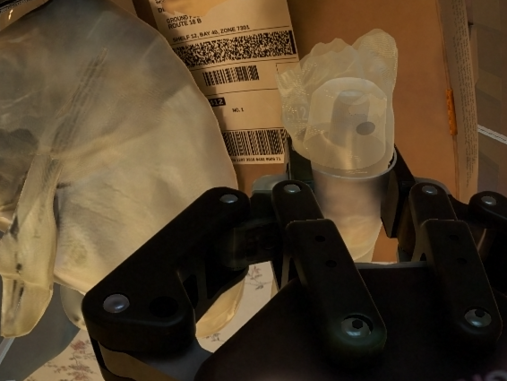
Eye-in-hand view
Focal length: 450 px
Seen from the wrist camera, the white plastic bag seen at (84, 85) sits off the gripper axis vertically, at 6mm up.
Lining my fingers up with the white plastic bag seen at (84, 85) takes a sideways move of 132mm to the left.
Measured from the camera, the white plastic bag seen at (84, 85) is 247mm away.
